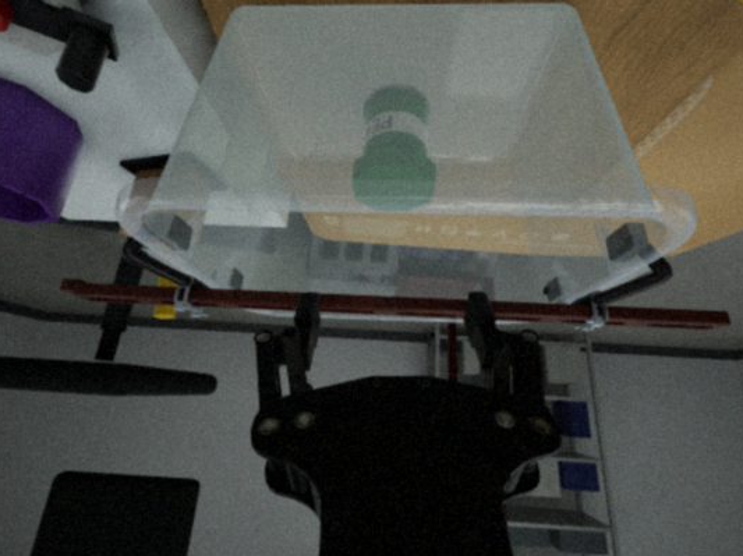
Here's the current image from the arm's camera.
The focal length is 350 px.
Input: Left or right of the gripper: the purple bin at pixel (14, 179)?
Output: left
Input: Does the clear plastic basket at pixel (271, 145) lie closer than 2 inches to the tips of the claw?
Output: no
Input: What's the along-axis gap between the gripper tips and the purple bin?
Output: about 4.6 inches
Input: Is point (637, 32) left or right of the robot hand?
Output: right
Input: distance gripper fingertips→point (4, 119)?
Output: about 12.0 inches
